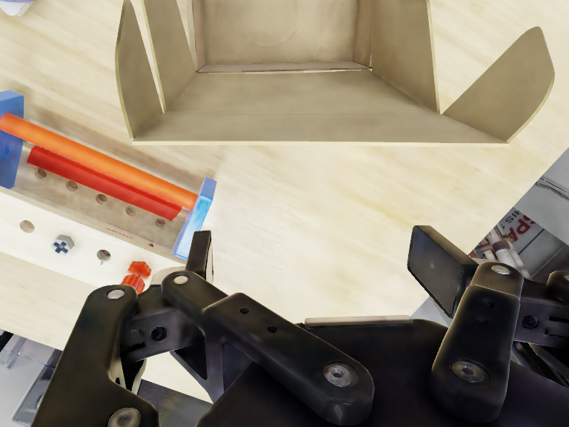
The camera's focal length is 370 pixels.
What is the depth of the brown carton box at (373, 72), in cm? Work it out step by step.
Real size ≈ 20.7 cm
Edge pixels: (115, 71), (554, 74)
Size in the image = √((554 - 115)² + (74 - 71)²) = 439 px
Depth = focal length · real size / size in the image = 370 · 20.7 / 439 = 17.4 cm
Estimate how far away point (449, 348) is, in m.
0.08
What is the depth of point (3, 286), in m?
0.56
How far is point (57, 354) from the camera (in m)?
0.76
